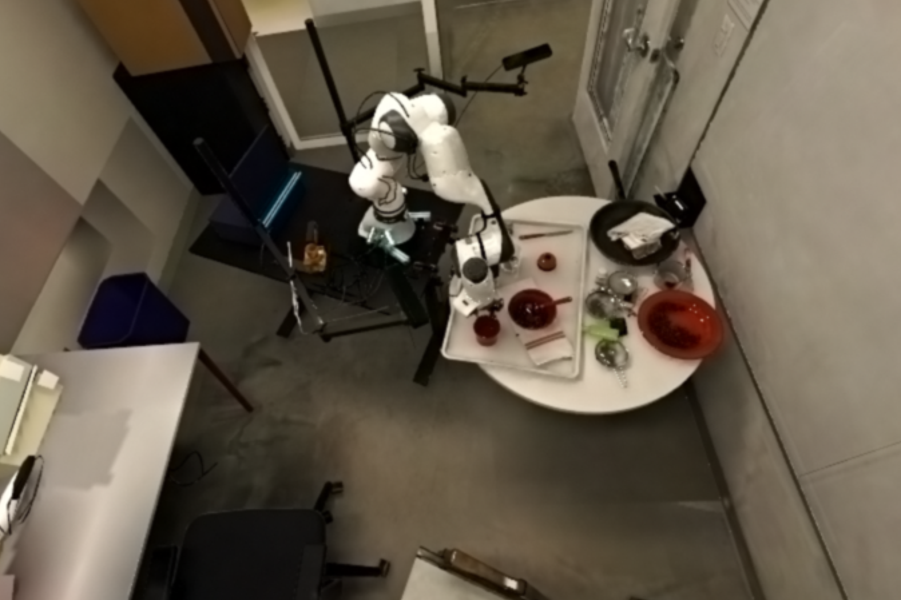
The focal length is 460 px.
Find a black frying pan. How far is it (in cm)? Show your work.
Location: (603, 242)
Endpoints: (598, 250), (646, 201)
Size in pixels = sqrt((646 - 598)**2 + (250 - 201)**2) = 69 px
Actual size ~ 27.1 cm
Distance = focal length * actual size / size in pixels = 460 * 27.1 / 69 = 180.7 cm
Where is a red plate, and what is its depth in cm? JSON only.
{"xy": [697, 310], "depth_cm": 153.9}
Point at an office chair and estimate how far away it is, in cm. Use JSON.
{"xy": [234, 591], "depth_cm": 152.0}
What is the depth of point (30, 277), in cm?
197.9
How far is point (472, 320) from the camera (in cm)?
164.5
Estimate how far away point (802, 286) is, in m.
1.30
